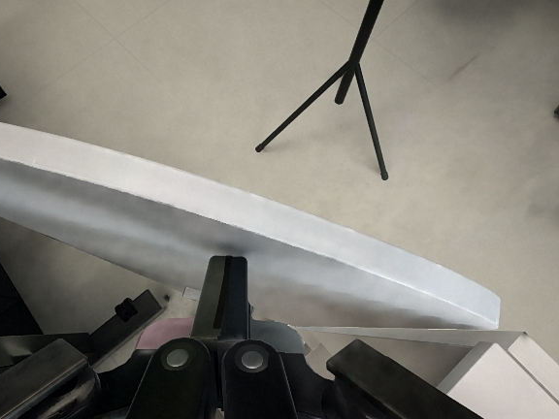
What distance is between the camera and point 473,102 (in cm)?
115.9

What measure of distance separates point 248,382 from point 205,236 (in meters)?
0.045

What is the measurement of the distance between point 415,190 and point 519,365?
38.99 inches

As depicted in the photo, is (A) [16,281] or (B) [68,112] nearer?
(A) [16,281]

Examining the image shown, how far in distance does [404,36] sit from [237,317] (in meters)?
1.362

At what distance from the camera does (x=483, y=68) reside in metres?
1.203

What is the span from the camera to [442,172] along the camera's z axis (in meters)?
1.077

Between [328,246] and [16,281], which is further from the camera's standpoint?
[16,281]

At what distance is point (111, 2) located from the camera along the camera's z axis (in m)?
1.214

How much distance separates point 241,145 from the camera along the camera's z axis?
3.497ft

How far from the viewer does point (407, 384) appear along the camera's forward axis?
0.059 metres

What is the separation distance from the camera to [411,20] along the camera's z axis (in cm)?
125.1

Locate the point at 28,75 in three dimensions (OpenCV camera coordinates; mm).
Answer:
(-822, -440, 1103)

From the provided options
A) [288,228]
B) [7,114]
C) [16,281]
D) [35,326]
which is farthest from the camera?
[7,114]

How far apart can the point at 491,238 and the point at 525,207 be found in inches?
5.61

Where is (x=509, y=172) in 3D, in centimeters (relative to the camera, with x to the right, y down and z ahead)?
(65.5, -10.8, 108.9)

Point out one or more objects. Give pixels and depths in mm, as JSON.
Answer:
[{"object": "toy fridge door", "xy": [5, 179], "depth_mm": 97}]

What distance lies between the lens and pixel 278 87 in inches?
44.82
